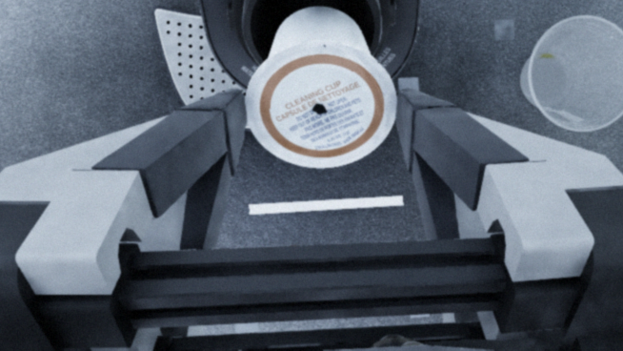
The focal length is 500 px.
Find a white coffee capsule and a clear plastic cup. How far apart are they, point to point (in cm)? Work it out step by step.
White coffee capsule: pixel (352, 103), depth ≈ 16.9 cm
Clear plastic cup: pixel (588, 74), depth ≈ 47.7 cm
Offset across the image ≈ 22.4 cm
Depth offset = 47.7 - 16.9 = 30.8 cm
Total distance = √(offset across the image² + depth offset²) = √(22.4² + 30.8²) = 38.1 cm
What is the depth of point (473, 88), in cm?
49.1
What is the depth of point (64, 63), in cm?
46.0
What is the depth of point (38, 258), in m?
0.075
